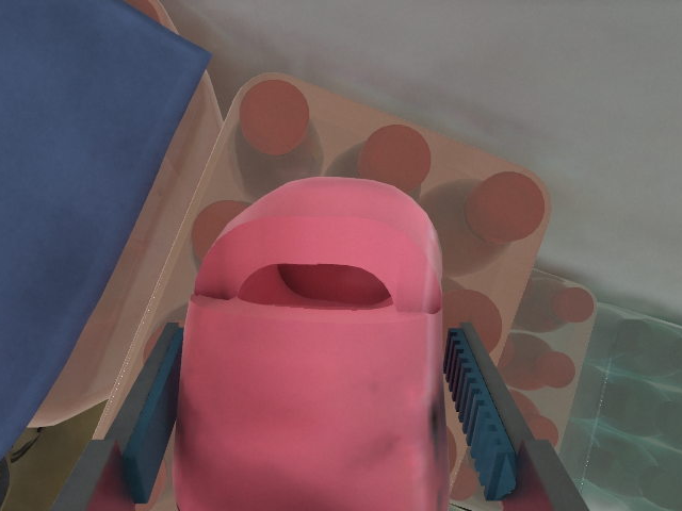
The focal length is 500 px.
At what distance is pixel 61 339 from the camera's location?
8.29 inches

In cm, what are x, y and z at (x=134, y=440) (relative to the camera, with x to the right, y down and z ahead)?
(-4.6, 4.2, 11.0)

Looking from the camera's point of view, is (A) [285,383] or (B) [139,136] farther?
(B) [139,136]

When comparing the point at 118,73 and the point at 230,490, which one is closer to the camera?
the point at 230,490

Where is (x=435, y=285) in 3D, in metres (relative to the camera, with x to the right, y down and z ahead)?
(0.025, 0.008, 0.136)

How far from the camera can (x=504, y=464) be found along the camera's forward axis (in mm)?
112

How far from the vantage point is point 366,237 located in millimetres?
135

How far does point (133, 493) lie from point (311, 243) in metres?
0.074

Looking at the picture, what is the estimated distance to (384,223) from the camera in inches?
5.29

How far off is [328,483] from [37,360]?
0.155 metres

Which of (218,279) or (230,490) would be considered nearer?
(230,490)

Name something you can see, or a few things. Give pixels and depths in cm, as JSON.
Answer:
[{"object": "folded pink towel", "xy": [312, 294], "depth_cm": 19.2}]

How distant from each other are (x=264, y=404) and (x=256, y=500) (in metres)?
0.024

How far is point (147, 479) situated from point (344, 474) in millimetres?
46

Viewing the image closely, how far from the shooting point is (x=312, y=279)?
19.0 cm

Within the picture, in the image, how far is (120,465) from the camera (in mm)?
105

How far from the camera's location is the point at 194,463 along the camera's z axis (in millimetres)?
124

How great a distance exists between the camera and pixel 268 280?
17.6 centimetres
